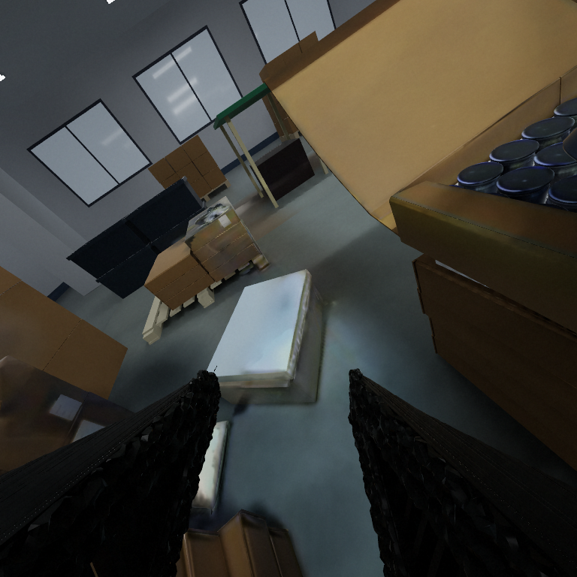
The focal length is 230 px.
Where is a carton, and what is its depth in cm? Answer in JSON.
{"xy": [250, 551], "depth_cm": 35.8}
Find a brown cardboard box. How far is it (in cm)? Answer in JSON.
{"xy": [528, 279], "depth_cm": 19.2}
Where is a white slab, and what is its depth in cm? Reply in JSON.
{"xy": [273, 324], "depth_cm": 70.5}
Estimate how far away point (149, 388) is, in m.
1.054
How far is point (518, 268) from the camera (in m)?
0.193
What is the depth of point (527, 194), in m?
0.224
